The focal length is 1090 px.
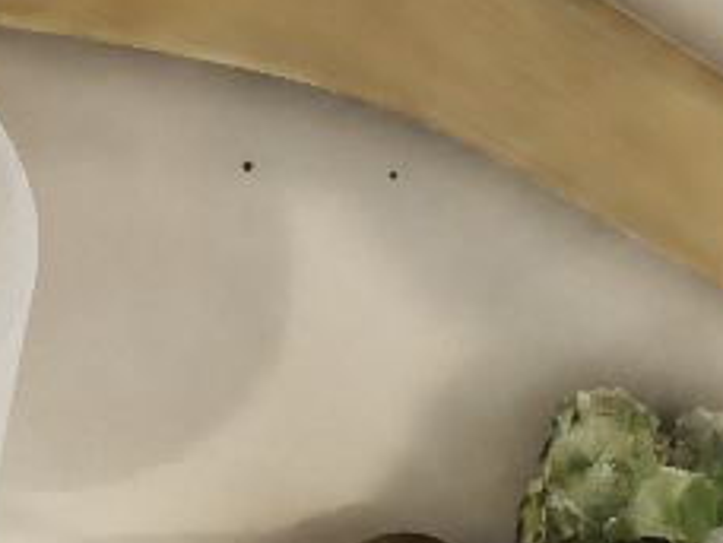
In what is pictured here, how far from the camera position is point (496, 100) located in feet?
0.411

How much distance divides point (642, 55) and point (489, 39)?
18 millimetres

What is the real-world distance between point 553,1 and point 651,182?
2.6 centimetres

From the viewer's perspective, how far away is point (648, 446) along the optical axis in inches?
5.62

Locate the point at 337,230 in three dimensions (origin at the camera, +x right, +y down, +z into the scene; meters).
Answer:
(-0.003, -0.005, 0.140)

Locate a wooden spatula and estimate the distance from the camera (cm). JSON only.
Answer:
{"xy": [489, 36], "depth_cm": 12.2}

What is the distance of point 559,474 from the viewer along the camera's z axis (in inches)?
5.76

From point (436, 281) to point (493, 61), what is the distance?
0.109 feet

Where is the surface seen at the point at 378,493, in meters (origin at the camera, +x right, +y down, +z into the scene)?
(0.003, 0.033, 0.161)

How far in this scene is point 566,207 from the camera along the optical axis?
14.1cm

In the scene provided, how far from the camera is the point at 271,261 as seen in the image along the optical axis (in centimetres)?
14.2

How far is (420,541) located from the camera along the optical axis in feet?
0.536

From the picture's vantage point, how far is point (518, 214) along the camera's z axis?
141mm

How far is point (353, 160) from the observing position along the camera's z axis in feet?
0.447

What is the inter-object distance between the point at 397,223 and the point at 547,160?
0.022m
